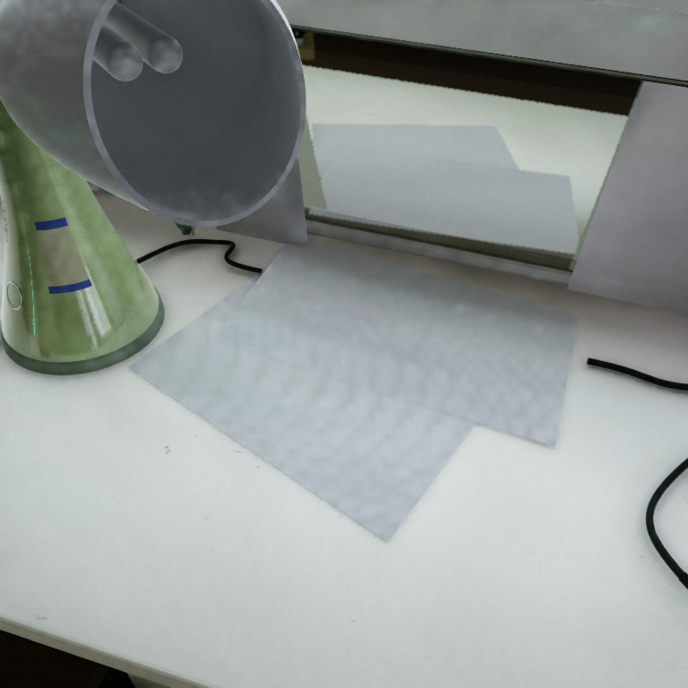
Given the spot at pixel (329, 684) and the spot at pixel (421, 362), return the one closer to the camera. The spot at pixel (329, 684).
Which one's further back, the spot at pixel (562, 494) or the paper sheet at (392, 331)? The paper sheet at (392, 331).
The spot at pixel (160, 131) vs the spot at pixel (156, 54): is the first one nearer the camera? No.
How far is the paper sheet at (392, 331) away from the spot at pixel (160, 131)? ~35.6cm.
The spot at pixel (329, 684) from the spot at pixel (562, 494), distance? ~21.0cm.
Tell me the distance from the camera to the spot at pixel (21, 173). ~44.2cm.
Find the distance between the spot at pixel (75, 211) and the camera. ~47.4cm.
